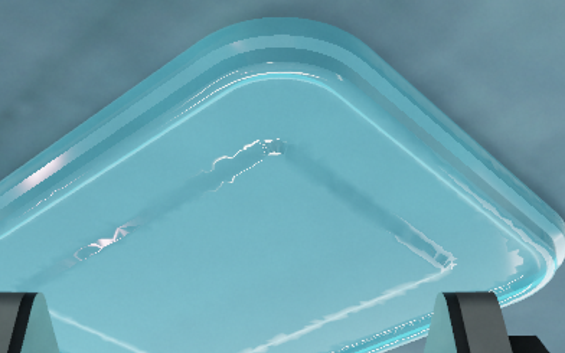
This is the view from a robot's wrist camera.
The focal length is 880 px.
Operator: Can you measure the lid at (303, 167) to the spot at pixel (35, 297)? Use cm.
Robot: 8.5 cm
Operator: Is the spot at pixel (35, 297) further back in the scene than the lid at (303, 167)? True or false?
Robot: false
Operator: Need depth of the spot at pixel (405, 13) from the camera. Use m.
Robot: 0.163 m
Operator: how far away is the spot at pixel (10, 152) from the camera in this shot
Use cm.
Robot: 19.2 cm
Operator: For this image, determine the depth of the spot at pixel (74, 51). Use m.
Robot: 0.168 m
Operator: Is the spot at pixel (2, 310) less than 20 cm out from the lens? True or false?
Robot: true
